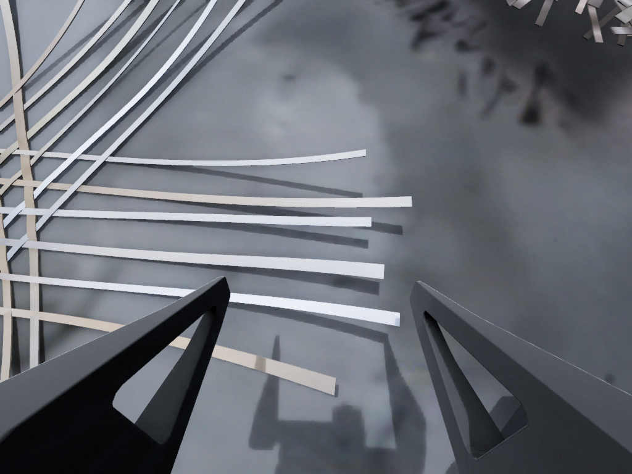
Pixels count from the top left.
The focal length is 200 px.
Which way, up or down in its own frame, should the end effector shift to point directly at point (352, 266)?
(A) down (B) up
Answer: (A)
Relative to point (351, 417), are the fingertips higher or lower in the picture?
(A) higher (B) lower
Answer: (A)
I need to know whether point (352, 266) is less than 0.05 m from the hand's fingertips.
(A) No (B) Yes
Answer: (A)
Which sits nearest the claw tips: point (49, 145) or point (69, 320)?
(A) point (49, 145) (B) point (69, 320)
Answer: (B)
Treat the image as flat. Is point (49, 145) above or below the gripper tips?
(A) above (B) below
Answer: (A)
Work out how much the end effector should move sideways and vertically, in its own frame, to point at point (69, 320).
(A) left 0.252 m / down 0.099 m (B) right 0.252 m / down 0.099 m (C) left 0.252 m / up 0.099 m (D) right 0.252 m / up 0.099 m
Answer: (A)
